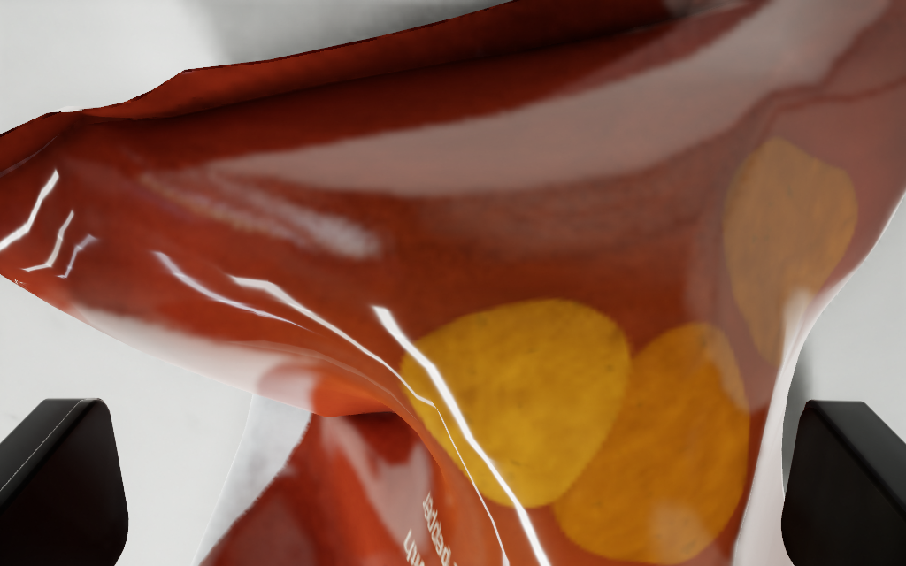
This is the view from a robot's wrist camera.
In the pointing direction, the distance still to close between the jaws and the spot at pixel (777,486) is 1.0 centimeters.
For the arm to point straight at the spot at pixel (777,486), its up/down shift in the gripper's own frame is 2.0 centimeters down.
To line up with the spot at pixel (51,38), the gripper must shift left.
Looking down the gripper's axis, the fingertips are behind the spot at pixel (125,359) by 4.0 centimeters.
From the viewpoint of this photo, the spot at pixel (51,38) is 12.1 centimeters away.
The TCP must translate sideways to align with the spot at pixel (125,359), by 6.4 centimeters left.
Judging by the wrist camera, the tool tip reaches alignment with the spot at pixel (51,38) by moving up.
